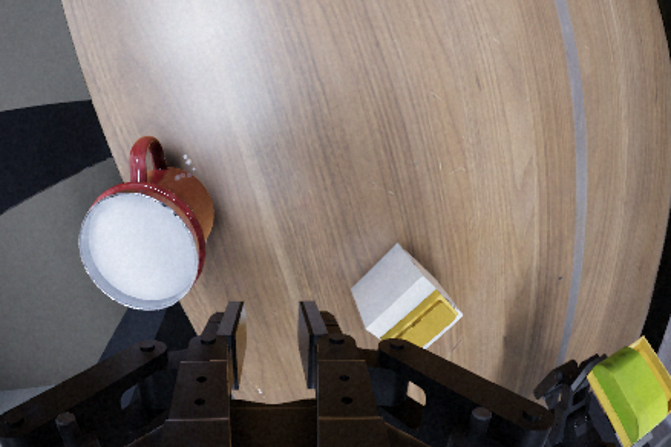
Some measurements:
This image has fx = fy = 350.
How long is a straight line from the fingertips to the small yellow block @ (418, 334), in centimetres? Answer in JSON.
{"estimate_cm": 17.6}
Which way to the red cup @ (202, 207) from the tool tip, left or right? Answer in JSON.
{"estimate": "left"}
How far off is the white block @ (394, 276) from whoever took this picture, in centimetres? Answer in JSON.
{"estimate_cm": 29.8}
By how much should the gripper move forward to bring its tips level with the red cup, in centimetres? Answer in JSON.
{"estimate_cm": 13.3}
